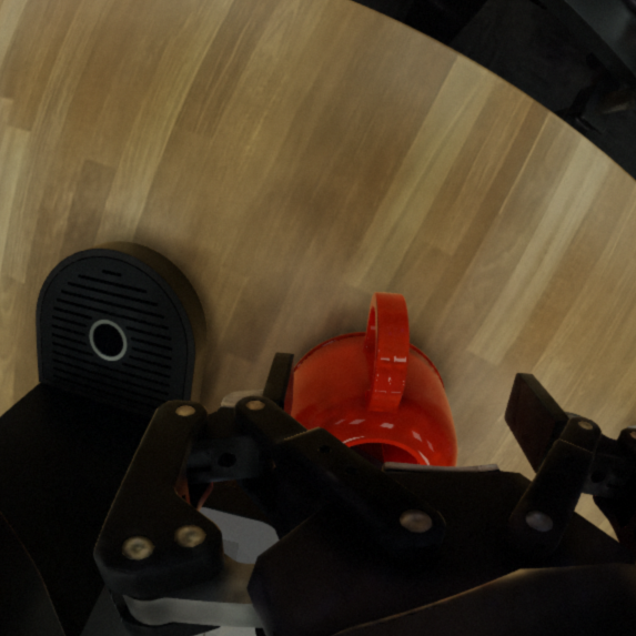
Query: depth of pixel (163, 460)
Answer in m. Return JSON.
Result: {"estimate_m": 0.087}
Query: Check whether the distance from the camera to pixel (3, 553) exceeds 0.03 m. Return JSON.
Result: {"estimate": true}
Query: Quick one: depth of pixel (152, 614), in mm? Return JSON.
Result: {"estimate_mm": 62}
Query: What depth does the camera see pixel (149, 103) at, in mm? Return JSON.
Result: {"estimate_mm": 230}
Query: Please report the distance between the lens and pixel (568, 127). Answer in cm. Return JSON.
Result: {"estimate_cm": 22.1}
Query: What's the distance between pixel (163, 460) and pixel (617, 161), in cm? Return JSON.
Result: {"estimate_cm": 120.5}
